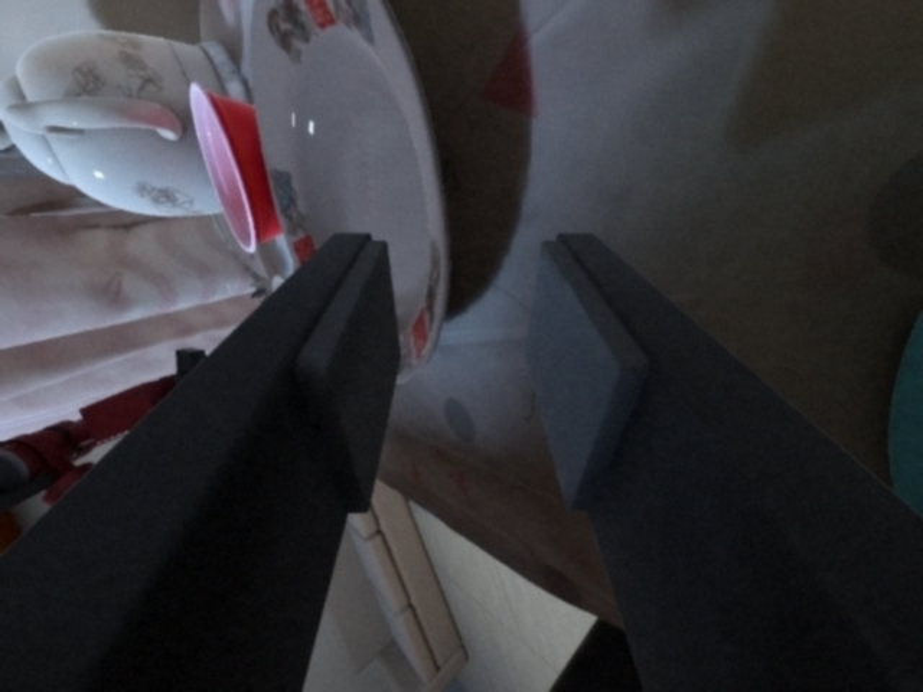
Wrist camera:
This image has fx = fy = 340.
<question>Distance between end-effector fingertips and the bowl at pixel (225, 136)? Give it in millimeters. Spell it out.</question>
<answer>two hundred fifty-one millimetres</answer>
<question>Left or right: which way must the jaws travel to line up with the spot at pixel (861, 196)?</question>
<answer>right</answer>
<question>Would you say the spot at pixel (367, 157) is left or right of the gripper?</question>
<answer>left</answer>
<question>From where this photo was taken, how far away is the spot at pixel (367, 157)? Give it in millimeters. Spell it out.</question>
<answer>one hundred ninety-five millimetres</answer>
